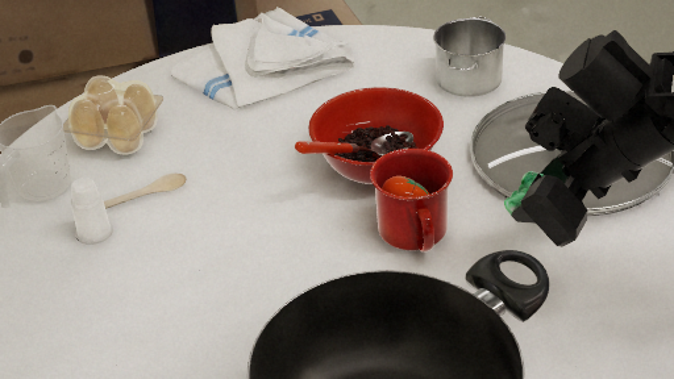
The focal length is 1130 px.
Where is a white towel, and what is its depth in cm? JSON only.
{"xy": [240, 74], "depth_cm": 154.6}
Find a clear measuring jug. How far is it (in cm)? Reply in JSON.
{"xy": [30, 153], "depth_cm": 131.5}
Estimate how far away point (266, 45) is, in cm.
156.5
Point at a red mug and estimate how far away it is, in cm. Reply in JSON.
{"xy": [400, 224], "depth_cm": 123.6}
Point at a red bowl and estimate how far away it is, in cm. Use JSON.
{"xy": [420, 112], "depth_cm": 140.1}
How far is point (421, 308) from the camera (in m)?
1.101
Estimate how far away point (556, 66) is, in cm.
154.3
